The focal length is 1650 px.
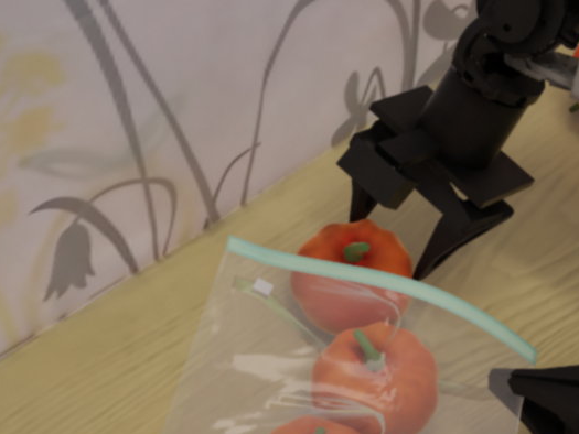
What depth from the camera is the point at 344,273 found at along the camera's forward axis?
103.7cm

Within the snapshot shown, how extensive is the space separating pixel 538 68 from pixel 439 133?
0.265ft

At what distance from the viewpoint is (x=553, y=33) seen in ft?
3.257

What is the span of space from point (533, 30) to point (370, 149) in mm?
122

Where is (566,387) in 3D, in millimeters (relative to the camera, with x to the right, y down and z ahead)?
(167, 103, 999)

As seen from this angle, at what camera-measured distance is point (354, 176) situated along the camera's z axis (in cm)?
101.8

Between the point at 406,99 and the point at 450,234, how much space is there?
99 mm

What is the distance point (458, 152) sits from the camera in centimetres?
106.3

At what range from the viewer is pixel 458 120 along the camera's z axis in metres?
1.052

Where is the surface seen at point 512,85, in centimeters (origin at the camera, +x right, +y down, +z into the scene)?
(14.0, -8.3, 104.0)

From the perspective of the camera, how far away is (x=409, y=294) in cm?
101.3

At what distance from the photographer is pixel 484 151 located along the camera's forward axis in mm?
1065

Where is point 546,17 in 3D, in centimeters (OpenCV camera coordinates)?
(15.4, -12.0, 99.3)

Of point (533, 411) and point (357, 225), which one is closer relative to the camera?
point (533, 411)

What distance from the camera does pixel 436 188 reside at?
3.524 ft

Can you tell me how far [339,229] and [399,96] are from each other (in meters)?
0.100

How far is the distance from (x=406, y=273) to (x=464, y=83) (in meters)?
0.147

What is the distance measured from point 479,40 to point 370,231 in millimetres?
152

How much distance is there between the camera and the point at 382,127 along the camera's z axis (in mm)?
1111

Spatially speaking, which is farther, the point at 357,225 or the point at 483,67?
the point at 357,225

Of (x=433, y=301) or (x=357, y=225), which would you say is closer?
(x=433, y=301)
